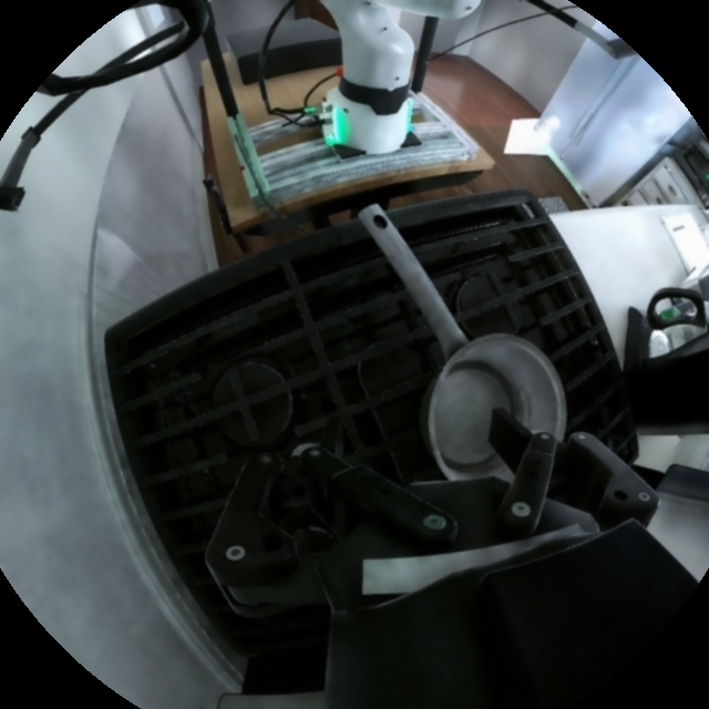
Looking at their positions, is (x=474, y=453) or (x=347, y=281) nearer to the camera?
(x=474, y=453)

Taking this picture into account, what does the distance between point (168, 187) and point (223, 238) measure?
511mm

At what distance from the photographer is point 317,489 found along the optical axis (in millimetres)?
103

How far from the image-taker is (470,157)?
1.652 ft

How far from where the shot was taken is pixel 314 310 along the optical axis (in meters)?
0.382

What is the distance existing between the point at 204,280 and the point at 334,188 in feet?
0.978

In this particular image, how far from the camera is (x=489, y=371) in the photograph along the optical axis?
315mm

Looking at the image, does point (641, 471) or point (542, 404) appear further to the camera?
point (641, 471)

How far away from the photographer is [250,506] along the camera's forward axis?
2.88 inches

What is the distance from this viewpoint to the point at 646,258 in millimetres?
430

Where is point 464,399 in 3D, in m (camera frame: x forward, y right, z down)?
(0.308, 0.126, 0.051)

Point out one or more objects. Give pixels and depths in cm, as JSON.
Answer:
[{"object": "stove grate", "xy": [263, 263], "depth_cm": 33.4}, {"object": "glass coffee pot", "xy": [674, 326], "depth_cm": 26.3}]

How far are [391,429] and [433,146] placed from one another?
55.6cm

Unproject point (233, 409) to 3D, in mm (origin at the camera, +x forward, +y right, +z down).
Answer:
(300, -138, 62)

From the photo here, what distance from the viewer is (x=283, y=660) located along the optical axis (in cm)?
23.2

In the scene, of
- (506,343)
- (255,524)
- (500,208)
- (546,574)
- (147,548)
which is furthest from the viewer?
(500,208)

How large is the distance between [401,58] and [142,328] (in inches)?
21.17

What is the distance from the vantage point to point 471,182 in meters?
1.524
